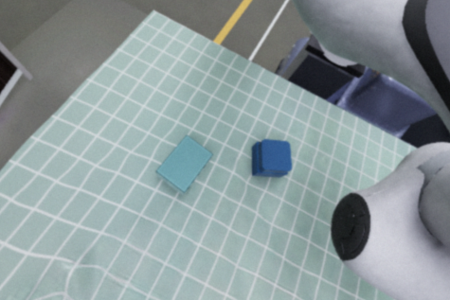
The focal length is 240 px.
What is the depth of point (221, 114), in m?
0.53
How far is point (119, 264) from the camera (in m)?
0.39
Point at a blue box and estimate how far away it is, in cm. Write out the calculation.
Pixel: (263, 157)
Edges: (252, 158), (291, 158)
Size in pixels = 291 − 252 = 39 px
Physical size ≈ 7.9 cm
Depth = focal length × physical size / size in pixels = 240 × 7.9 / 39 = 48.6 cm
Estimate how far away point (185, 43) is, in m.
0.58
